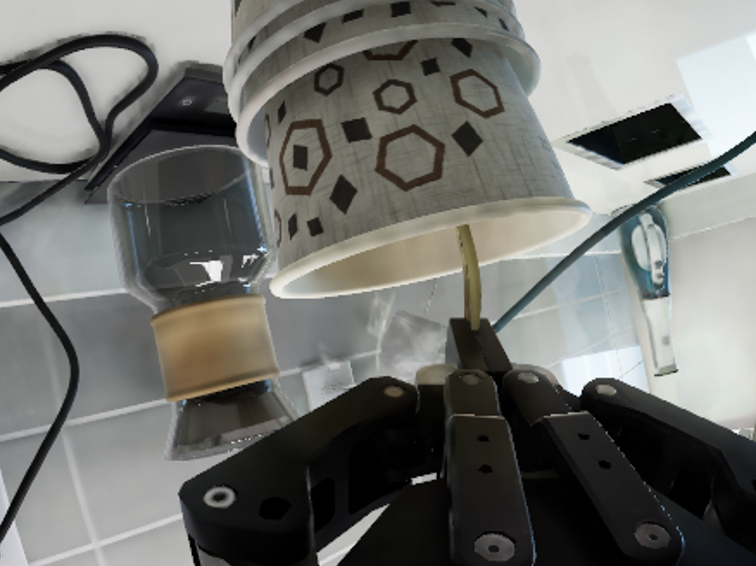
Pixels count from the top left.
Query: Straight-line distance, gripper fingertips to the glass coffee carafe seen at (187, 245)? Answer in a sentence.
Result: It measures 248 millimeters.
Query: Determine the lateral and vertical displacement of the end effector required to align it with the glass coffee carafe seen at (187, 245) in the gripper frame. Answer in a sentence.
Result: The alignment correction needed for the glass coffee carafe seen at (187, 245) in the tool frame is 152 millimeters left and 19 millimeters down.
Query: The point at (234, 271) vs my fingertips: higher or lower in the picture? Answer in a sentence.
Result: In the picture, the point at (234, 271) appears higher than the fingertips.
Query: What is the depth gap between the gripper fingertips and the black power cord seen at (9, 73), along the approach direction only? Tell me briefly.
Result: About 117 millimeters along the axis.
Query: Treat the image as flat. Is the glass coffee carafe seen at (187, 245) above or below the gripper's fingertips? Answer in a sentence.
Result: In the image, the glass coffee carafe seen at (187, 245) is above the gripper's fingertips.
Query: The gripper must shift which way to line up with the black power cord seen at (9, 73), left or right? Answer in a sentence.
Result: It's left for the black power cord seen at (9, 73).
